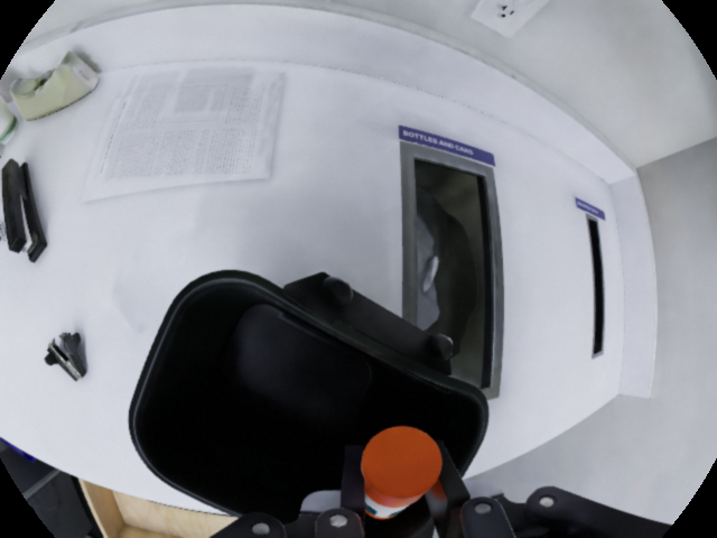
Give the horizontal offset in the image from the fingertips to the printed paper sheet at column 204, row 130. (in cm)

19.8 cm left.

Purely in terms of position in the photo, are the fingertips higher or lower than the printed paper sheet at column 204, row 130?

Lower.

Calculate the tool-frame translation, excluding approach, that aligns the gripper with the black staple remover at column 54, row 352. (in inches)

14.0 in left, 0.4 in down.

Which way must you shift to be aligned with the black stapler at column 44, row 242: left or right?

Left.

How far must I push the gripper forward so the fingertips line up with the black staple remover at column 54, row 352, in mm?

About 73 mm.

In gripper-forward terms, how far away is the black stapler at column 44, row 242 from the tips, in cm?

About 8.6 cm.

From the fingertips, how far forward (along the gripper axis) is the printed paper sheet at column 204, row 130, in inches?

About 6.5 in.

